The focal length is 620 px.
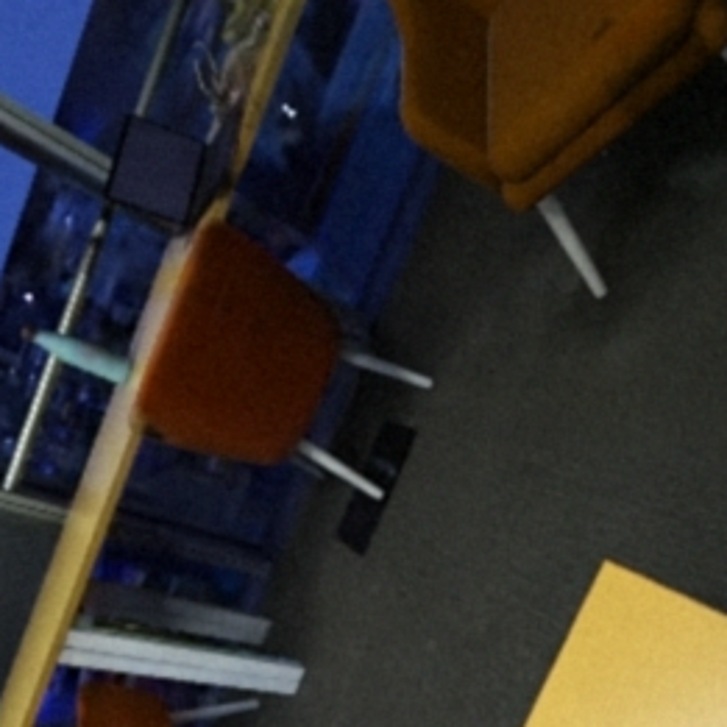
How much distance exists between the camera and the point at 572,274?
1.662 meters

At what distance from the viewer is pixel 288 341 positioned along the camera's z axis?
5.732ft

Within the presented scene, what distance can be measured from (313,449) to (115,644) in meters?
0.781

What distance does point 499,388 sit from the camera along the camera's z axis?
1697 mm

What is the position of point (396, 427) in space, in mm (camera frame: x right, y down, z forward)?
(120, 249, 2049)

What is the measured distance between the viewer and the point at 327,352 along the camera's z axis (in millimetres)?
1824

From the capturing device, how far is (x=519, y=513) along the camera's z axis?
141.2cm

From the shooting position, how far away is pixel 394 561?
5.719ft

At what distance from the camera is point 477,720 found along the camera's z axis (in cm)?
120.6

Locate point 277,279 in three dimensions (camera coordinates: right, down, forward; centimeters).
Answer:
(-19.2, -14.7, 171.1)

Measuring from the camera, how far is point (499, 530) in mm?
1439
